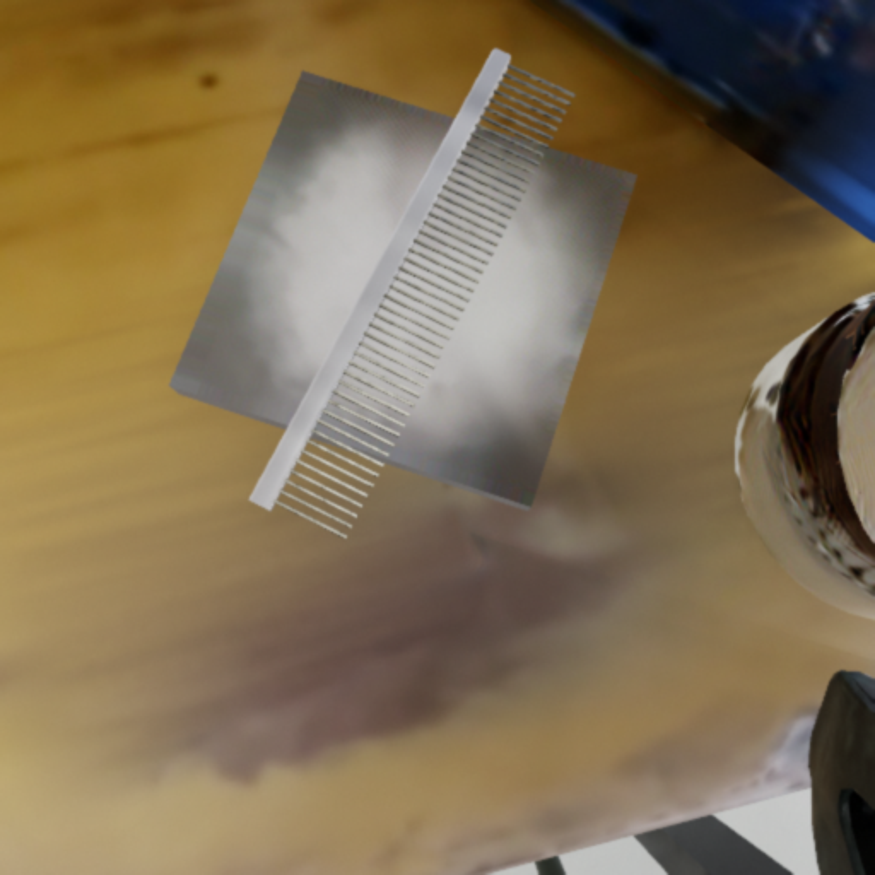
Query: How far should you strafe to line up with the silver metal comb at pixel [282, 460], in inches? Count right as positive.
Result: -1.3
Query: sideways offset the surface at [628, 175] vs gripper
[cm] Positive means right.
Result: +6.7
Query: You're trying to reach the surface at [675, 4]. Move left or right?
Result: right
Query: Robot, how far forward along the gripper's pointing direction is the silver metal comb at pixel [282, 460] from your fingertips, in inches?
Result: 5.2
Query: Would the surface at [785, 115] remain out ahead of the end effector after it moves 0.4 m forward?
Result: no
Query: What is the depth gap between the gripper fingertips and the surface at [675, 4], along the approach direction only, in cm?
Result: 20.4
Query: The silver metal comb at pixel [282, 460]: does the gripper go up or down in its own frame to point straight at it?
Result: down
